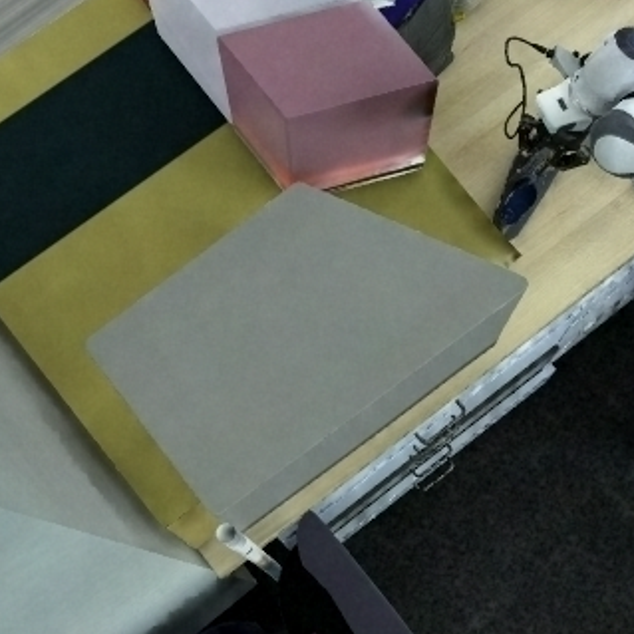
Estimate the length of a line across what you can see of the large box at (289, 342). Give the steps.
Actual size ≈ 43.7 cm
Endpoints: (156, 443), (431, 236)
Size in pixels = √((431 − 156)² + (443 − 236)²) = 344 px
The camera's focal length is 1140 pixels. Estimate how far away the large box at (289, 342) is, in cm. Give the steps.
Depth = focal length × actual size / size in pixels = 1140 × 43.7 / 344 = 144.8 cm
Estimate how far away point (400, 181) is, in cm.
179.4
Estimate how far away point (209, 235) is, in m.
1.758
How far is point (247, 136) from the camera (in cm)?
174.0
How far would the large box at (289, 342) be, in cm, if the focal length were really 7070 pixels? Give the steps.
Depth = focal length × actual size / size in pixels = 7070 × 43.7 / 344 = 898.1 cm
